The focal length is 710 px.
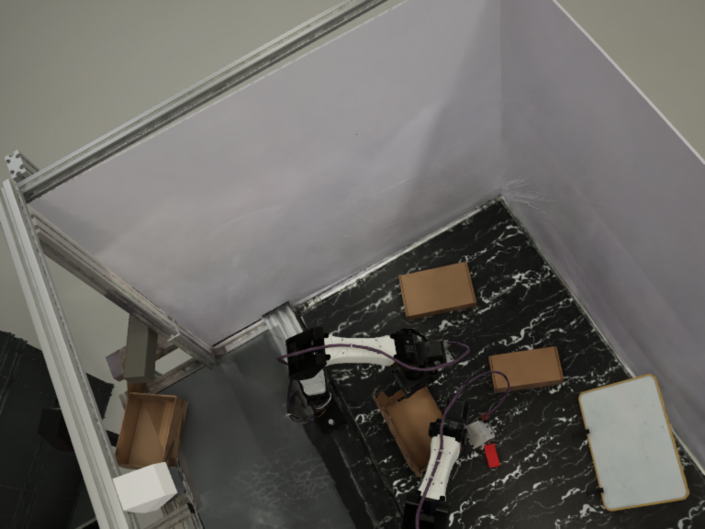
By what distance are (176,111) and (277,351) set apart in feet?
3.143

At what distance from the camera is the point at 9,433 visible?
244.5cm

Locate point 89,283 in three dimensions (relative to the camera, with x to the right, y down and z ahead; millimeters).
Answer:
(-561, 40, 1522)

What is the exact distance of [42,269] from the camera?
3.998 ft

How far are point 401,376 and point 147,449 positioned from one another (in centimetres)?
80.2

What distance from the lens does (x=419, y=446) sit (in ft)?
6.366

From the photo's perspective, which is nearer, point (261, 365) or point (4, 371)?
point (261, 365)

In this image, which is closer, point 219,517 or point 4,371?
point 219,517

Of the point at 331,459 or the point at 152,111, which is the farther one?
the point at 331,459

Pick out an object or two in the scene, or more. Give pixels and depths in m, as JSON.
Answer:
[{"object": "white board", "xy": [639, 414], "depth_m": 1.769}, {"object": "small closed cardboard box", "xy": [525, 377], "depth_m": 1.915}]

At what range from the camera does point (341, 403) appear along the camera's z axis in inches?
80.66

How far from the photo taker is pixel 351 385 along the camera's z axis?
2.053m

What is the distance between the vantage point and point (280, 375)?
210.7cm

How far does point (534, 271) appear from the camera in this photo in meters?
2.084

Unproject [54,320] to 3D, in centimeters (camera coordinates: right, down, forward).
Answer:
(-48.4, 9.0, 116.1)

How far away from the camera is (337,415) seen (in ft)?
6.586

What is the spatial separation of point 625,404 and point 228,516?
3.612 ft

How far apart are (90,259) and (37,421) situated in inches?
52.13
